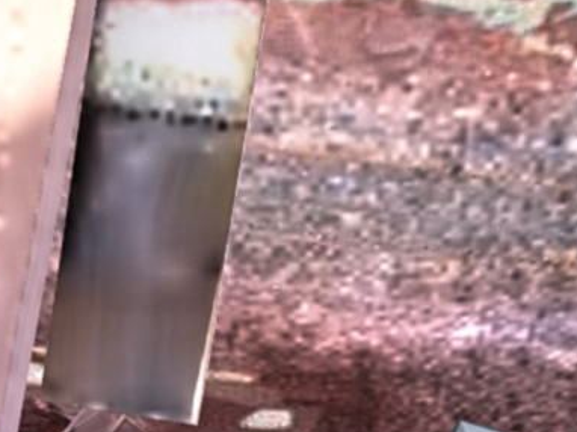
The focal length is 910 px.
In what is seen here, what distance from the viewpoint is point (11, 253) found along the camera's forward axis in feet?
0.418

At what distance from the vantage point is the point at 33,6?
0.119 metres

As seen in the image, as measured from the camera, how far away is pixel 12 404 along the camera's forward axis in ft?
0.455

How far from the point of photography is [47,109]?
0.403 feet

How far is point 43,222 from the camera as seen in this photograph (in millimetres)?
131
